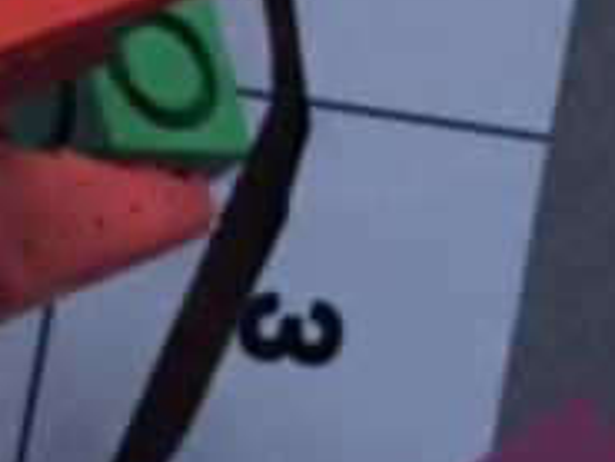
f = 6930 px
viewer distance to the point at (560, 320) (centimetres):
84.2
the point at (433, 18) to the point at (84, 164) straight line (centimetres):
8.9
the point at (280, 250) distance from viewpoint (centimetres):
84.5
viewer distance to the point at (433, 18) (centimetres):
85.5
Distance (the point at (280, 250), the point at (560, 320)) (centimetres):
3.5
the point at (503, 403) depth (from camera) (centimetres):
83.9
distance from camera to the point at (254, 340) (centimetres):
84.1
